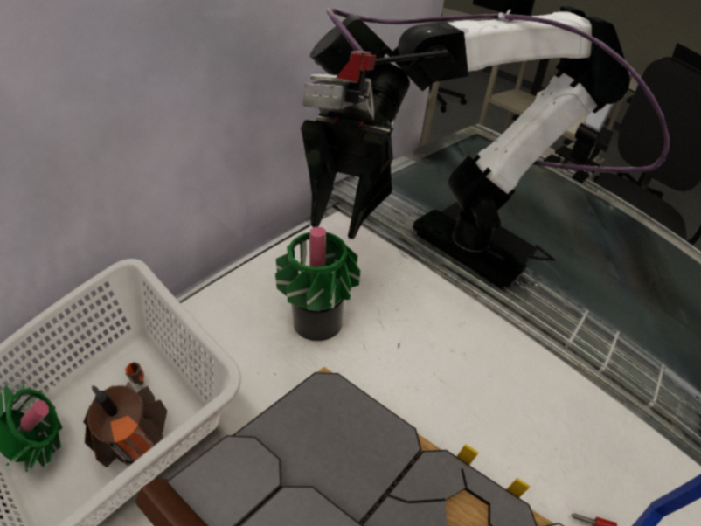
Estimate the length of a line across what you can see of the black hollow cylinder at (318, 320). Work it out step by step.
Actual size ≈ 6.7 cm
Opposite edges: (292, 323), (343, 319)
Size in pixels = √((343 − 292)² + (323 − 319)²) = 51 px
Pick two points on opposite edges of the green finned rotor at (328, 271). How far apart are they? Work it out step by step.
Actual size ≈ 9.8 cm
Opposite edges: (277, 271), (360, 271)
Size in pixels = 360 − 277 = 83 px
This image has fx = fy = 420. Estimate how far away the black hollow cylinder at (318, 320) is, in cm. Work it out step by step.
Depth = focal length × actual size ÷ size in pixels = 420 × 6.7 ÷ 51 = 55.2 cm
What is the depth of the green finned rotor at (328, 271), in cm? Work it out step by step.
Depth = focal length × actual size ÷ size in pixels = 420 × 9.8 ÷ 83 = 49.6 cm
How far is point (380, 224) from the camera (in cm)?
74.2
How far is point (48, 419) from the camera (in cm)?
37.9
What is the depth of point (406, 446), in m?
0.34
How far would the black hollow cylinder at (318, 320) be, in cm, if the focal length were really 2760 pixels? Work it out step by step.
Depth = focal length × actual size ÷ size in pixels = 2760 × 6.7 ÷ 51 = 362.6 cm
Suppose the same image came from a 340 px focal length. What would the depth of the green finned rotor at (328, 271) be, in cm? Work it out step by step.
Depth = focal length × actual size ÷ size in pixels = 340 × 9.8 ÷ 83 = 40.1 cm
